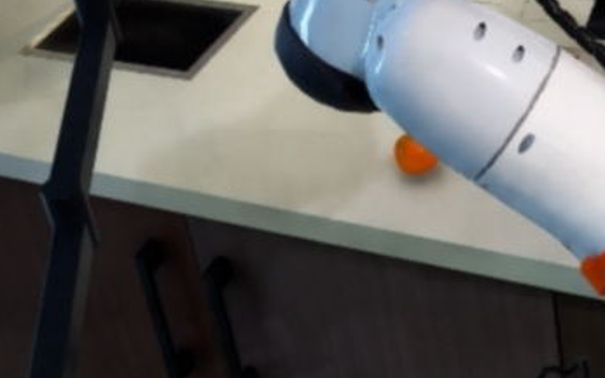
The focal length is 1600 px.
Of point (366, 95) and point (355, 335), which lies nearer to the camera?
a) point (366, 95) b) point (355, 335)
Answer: a
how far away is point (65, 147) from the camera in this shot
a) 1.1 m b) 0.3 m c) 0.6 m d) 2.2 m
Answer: a
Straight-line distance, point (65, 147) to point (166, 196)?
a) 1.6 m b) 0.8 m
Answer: b
